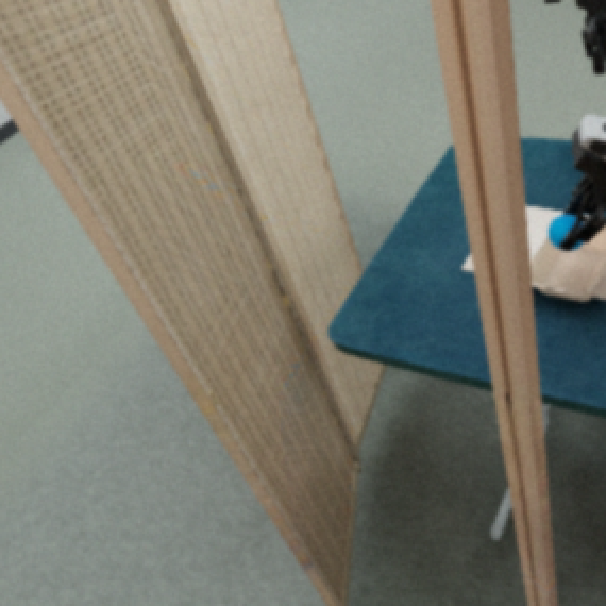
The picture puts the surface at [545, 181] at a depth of 1.38 m.
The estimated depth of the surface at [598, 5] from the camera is 1.08 m.
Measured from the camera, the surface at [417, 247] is 1.35 m away.
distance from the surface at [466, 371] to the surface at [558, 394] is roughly 0.15 m
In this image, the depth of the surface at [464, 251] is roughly 1.30 m.
